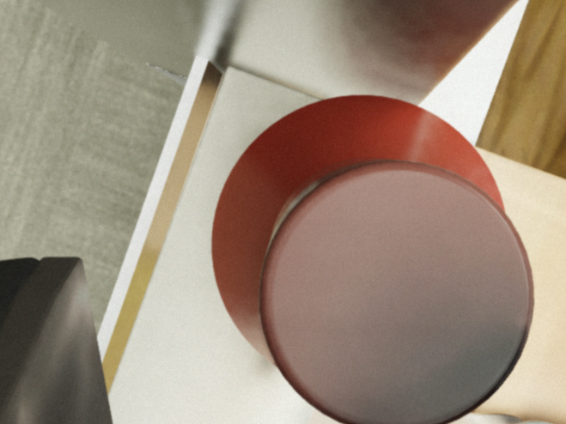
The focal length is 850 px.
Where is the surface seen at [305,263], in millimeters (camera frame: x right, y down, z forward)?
(2, 4, 64)

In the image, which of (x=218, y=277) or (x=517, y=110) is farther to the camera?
(x=517, y=110)

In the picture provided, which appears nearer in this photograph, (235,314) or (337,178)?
(337,178)

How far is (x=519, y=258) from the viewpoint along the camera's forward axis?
0.209ft

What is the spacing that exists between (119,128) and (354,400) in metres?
0.824

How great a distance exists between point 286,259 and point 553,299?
0.855 ft

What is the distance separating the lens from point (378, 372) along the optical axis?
0.211ft

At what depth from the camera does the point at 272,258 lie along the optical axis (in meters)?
0.064

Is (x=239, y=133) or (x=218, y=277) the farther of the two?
(x=239, y=133)

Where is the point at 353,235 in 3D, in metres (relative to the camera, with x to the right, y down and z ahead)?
(0.005, 0.002, 0.064)

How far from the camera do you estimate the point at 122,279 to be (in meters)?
0.183

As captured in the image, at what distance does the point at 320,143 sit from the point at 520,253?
3.5 centimetres

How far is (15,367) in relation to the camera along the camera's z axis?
0.062 m

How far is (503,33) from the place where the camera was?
0.298 meters

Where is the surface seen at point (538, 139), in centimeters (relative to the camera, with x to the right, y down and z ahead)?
(13.1, -3.7, 43.0)

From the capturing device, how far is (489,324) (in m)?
0.064

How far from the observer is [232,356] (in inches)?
6.73

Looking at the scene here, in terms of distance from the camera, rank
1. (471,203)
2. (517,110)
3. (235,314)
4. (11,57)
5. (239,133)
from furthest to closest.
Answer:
(11,57) > (517,110) > (239,133) > (235,314) > (471,203)

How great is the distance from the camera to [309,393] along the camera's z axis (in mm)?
65

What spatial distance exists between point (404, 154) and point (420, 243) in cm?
2.9

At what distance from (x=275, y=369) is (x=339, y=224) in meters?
0.112

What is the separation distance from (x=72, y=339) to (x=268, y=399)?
4.03 inches

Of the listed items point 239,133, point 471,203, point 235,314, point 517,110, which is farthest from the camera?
point 517,110
